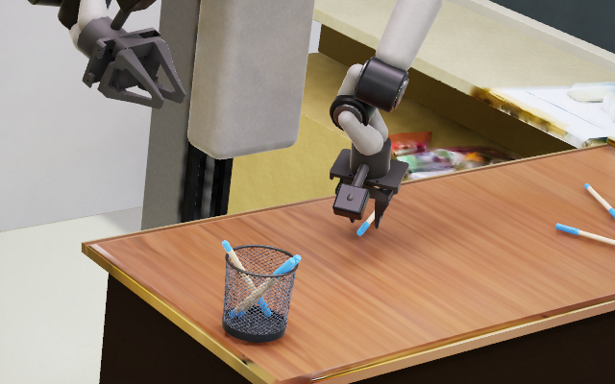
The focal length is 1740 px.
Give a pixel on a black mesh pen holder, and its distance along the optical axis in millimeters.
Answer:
(271, 329), 2184 millimeters

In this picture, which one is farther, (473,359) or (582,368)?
(582,368)

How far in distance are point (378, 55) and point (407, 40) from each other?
1.80 inches

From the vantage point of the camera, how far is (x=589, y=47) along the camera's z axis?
137.83 inches

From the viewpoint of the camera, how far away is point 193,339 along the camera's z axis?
227.0 cm

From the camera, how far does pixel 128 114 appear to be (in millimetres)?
4289

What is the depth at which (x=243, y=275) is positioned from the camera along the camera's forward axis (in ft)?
7.20

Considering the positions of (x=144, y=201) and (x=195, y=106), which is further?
(x=144, y=201)

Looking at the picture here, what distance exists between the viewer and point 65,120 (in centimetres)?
418.0

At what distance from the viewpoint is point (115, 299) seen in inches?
95.03

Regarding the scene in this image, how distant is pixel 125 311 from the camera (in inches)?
94.40

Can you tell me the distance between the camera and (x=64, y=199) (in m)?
4.27

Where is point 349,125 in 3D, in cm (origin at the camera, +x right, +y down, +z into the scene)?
(5.8, -9.3, 240.6)

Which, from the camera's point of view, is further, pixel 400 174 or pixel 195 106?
pixel 195 106

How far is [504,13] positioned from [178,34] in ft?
3.69

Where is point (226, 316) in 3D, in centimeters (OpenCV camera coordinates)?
(-10.3, 15.7, 219.5)

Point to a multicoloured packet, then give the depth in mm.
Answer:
(427, 162), 3473 mm

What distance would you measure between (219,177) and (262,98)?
22.7 cm

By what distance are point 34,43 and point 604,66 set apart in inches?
53.77
